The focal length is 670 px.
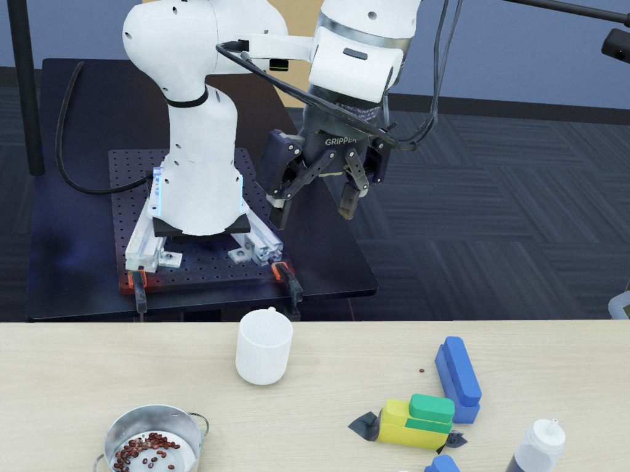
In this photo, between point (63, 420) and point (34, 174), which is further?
point (34, 174)

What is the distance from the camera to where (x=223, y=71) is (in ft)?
3.423

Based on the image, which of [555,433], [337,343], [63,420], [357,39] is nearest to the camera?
[357,39]

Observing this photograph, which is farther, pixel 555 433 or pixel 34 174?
pixel 34 174

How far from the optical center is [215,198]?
3.802 feet

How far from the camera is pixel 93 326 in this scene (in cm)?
104.7

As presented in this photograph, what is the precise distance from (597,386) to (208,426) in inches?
25.59

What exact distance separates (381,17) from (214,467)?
0.610 m

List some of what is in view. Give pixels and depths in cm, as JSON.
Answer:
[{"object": "silver metal container", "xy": [163, 420], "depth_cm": 89.6}, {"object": "blue toy block", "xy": [451, 372], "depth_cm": 102.7}, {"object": "white mug", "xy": [268, 338], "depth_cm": 103.6}, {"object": "green toy block", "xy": [442, 412], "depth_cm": 91.2}]

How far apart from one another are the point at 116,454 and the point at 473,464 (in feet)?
1.600

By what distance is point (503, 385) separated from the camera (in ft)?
3.542

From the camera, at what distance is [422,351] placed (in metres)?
1.114

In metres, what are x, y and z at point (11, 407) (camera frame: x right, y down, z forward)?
(-0.410, 0.232, 0.906)

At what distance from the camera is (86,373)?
970 mm

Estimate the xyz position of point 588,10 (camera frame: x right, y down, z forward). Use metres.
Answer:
(0.510, -0.422, 1.249)

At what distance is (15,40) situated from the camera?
1.191 meters

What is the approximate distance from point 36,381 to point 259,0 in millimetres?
647

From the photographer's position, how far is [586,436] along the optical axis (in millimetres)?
1019
